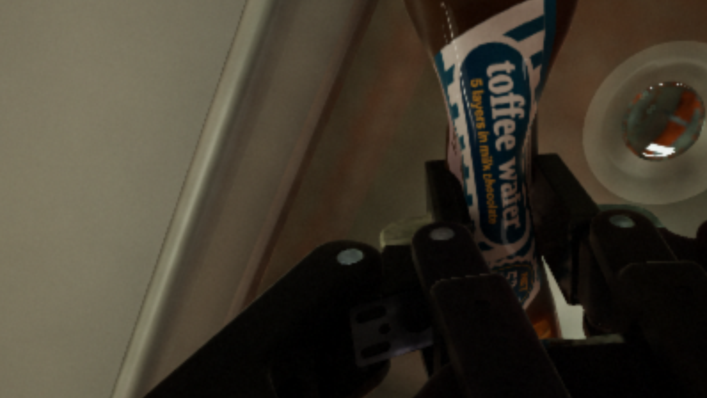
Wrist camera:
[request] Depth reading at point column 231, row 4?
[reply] 224 mm
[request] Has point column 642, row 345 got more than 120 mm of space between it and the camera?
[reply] No
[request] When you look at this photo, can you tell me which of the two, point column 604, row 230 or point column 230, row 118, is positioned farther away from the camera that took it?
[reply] Point column 230, row 118
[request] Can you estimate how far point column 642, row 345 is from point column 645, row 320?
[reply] 4 mm
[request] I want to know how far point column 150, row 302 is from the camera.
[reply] 271 mm
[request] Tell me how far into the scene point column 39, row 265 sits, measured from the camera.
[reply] 267 mm
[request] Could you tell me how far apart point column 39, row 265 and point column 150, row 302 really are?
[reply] 44 mm
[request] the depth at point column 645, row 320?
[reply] 97 mm
